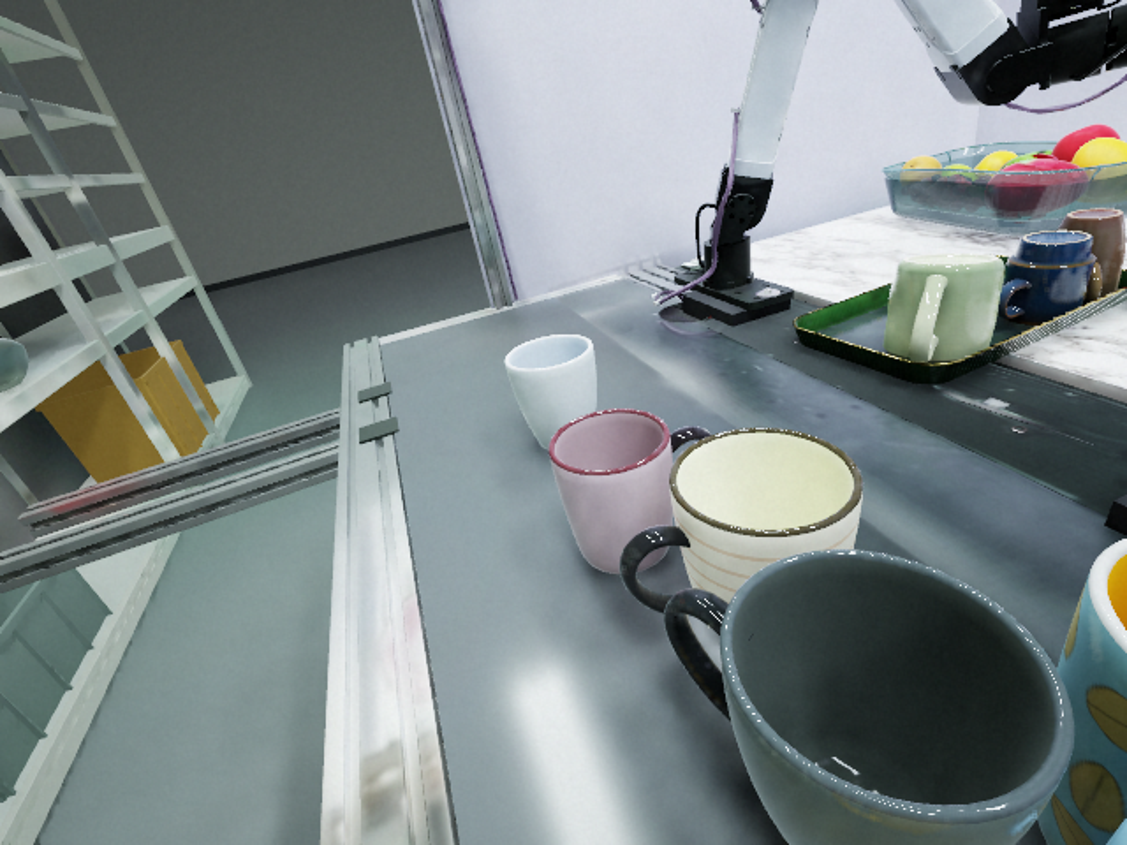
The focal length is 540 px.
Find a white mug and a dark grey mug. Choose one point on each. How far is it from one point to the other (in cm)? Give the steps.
White mug: pixel (545, 400), depth ≈ 46.0 cm
Dark grey mug: pixel (883, 747), depth ≈ 22.3 cm
Gap in the image plane ≈ 21.3 cm
Depth gap = 46.0 - 22.3 = 23.7 cm
Straight-line distance = sqrt(gap in the image plane^2 + depth gap^2) = sqrt(21.3^2 + 23.7^2) = 31.9 cm
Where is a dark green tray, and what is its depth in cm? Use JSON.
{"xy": [853, 317], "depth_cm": 63.9}
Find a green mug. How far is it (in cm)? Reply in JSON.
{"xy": [965, 287], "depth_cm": 46.2}
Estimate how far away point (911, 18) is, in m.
0.584
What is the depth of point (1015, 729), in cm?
16.7
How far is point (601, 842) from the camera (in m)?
0.227
